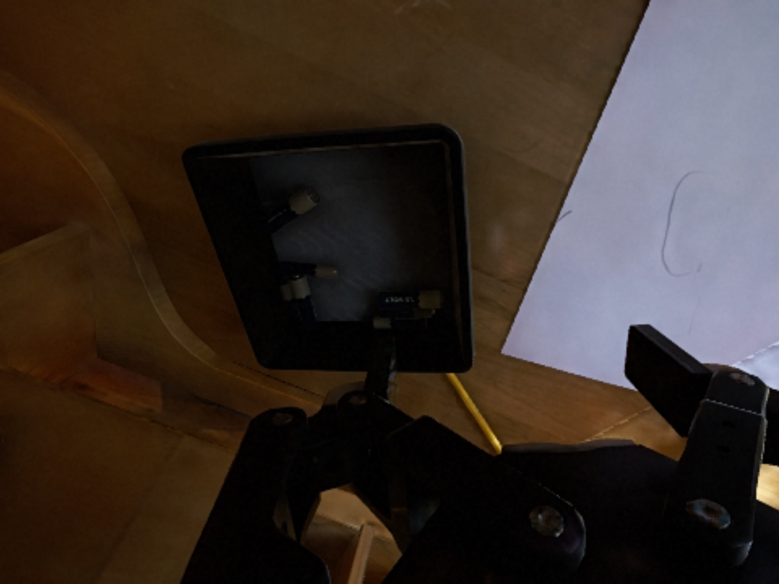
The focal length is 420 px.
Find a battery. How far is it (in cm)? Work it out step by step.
Position in the image: (275, 223)
Opposite edges: (259, 230), (316, 192)
Size in the image = √((316 - 259)² + (230 - 192)²) = 69 px
Actual size ≈ 5.2 cm
Distance from the camera = focal length · actual size / size in the image = 420 · 5.2 / 69 = 31.7 cm
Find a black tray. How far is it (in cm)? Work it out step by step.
Position in the image: (370, 203)
Opposite edges: (219, 261), (470, 246)
Size in the image = √((470 - 219)² + (261 - 246)²) = 251 px
Actual size ≈ 16.9 cm
Distance from the camera = focal length · actual size / size in the image = 420 · 16.9 / 251 = 28.3 cm
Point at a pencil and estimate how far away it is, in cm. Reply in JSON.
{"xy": [490, 437], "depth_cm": 39.2}
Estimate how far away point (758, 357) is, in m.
0.317
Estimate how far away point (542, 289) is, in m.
0.313
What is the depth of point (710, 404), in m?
0.092
